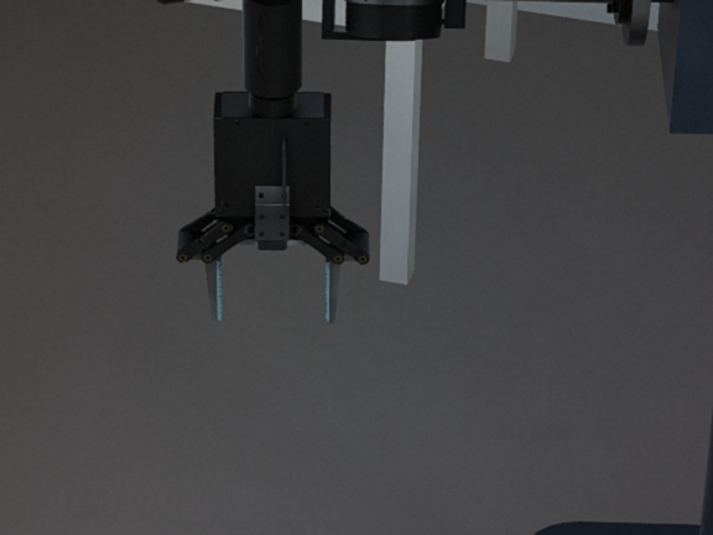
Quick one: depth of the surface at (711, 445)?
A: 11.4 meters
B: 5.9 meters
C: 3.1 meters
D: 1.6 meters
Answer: C
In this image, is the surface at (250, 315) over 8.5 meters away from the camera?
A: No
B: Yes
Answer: A
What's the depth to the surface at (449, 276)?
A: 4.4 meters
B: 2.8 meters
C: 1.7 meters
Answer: A
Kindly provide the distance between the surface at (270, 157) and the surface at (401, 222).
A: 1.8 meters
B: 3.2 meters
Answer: A
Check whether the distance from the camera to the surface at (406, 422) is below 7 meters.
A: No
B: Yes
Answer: B
